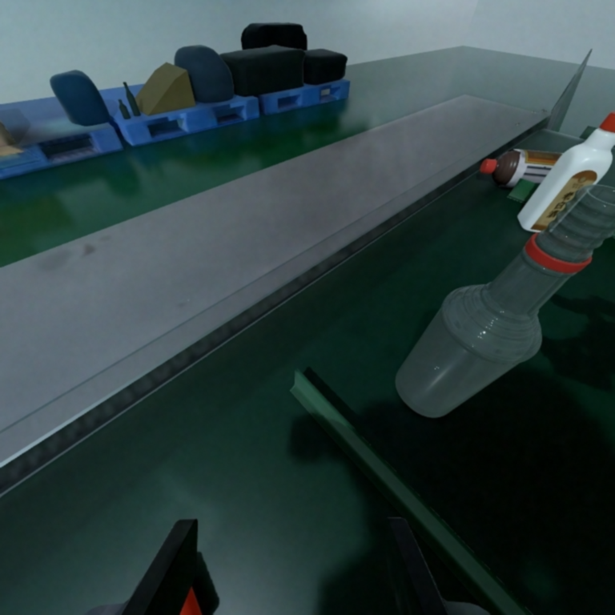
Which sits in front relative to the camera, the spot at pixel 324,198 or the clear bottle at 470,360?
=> The clear bottle at 470,360.
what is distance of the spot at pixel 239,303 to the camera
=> 33.6cm.
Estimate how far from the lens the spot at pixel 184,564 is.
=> 8.7cm.
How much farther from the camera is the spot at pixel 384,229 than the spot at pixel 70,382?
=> 20.4cm.
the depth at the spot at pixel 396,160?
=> 64.8cm.
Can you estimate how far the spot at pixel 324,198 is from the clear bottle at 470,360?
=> 43.1cm.
